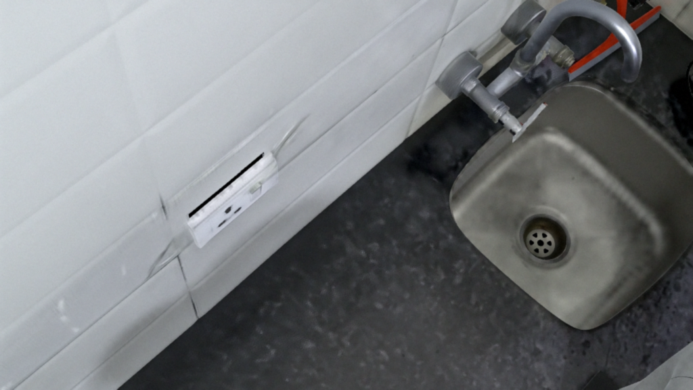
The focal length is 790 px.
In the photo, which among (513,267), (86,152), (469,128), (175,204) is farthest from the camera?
(513,267)

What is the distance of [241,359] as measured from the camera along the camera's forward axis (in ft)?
3.82

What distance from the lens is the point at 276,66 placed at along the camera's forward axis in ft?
2.37

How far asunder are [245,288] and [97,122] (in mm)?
675

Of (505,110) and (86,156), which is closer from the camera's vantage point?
(86,156)

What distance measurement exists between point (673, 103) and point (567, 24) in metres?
0.24

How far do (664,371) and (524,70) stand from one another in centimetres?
48.3

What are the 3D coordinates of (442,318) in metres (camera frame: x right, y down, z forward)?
(0.148, 0.190, 1.222)

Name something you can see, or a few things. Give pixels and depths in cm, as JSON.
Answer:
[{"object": "wall socket", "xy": [208, 219], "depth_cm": 85.7}, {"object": "orange squeegee", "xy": [604, 49], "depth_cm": 141.6}, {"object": "tap handle", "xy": [513, 126], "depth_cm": 117.4}, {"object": "grey wall tap", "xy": [452, 88], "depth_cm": 118.2}]

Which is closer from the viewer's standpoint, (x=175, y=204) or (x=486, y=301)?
(x=175, y=204)

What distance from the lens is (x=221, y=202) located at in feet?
2.81

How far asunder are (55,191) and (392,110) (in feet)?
2.06

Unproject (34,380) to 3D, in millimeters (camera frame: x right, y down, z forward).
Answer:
(-336, 200, 855)

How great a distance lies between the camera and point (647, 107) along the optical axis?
1.41m

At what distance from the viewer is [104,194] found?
65.2 centimetres

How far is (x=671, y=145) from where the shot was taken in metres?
1.41

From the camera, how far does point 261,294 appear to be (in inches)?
47.43

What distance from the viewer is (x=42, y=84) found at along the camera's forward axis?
18.86 inches
